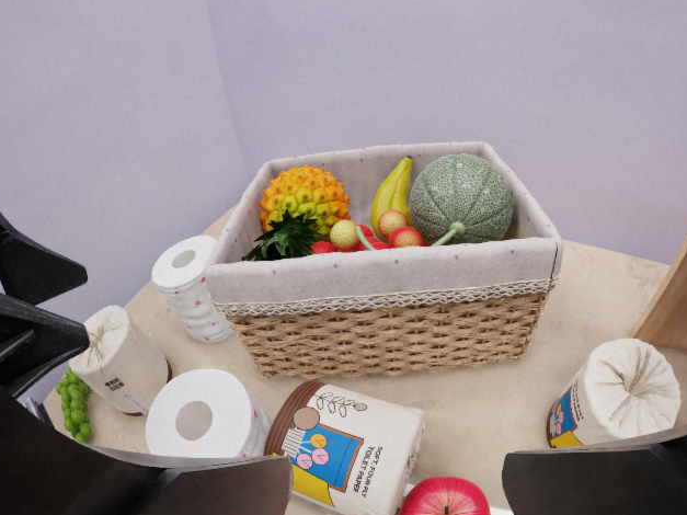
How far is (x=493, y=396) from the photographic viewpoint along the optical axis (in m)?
0.320

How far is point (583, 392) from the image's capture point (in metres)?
0.204

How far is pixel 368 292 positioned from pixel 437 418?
0.567 ft

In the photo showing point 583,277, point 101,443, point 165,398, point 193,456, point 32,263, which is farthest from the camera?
point 583,277

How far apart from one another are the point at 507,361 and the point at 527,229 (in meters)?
0.164

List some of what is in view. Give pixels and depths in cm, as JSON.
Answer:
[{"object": "green grapes", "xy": [79, 405], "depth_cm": 33.7}]

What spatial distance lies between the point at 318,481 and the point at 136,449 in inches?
11.63

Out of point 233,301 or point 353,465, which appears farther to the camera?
point 233,301

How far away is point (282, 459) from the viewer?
0.073m

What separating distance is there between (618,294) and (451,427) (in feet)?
1.150

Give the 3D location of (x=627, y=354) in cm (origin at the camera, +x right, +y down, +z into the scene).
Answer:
(25.9, 9.0, 20.7)

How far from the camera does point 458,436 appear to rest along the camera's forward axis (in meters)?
0.293

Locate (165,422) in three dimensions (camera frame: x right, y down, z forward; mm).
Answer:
(-159, 143, 230)

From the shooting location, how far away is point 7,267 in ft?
0.481

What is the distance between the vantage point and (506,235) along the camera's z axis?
36.1 centimetres

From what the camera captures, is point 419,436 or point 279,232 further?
point 279,232

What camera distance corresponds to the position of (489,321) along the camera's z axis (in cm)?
29.8

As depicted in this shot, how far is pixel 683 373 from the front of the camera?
0.246 meters
